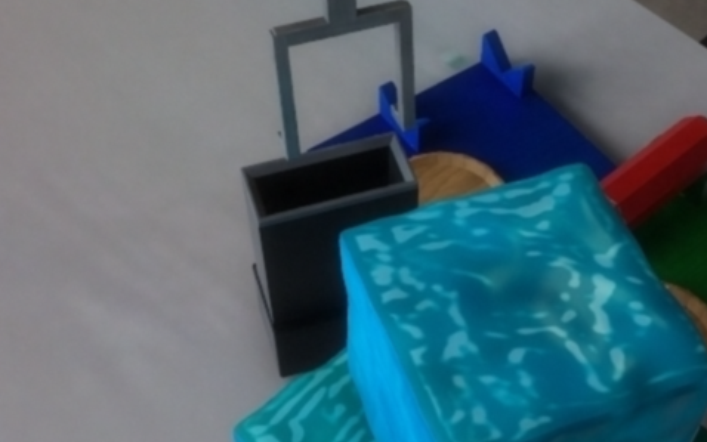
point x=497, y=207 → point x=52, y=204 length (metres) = 0.24
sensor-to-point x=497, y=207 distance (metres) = 0.24
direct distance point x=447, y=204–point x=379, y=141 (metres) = 0.11
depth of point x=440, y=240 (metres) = 0.23
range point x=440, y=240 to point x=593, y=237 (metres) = 0.03
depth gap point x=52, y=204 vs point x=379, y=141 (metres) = 0.09
